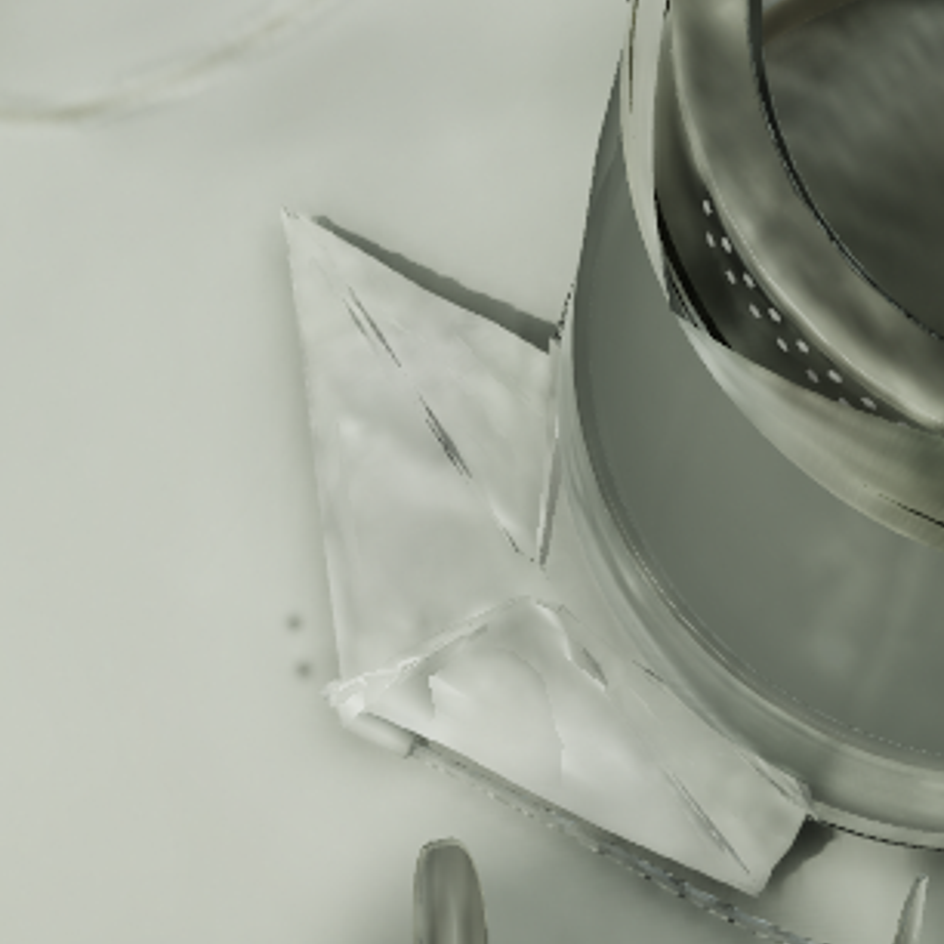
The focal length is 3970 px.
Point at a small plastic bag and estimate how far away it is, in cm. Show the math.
Pixel: (488, 575)
Edge pixels: (287, 245), (617, 836)
Size in the image = √((617 − 287)² + (836 − 245)²) = 677 px
Actual size ≈ 12.4 cm
Distance from the camera = focal length × actual size ÷ size in the image = 3970 × 12.4 ÷ 677 = 72.7 cm
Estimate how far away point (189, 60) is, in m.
0.741
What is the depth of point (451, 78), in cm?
74.4
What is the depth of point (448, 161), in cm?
74.0
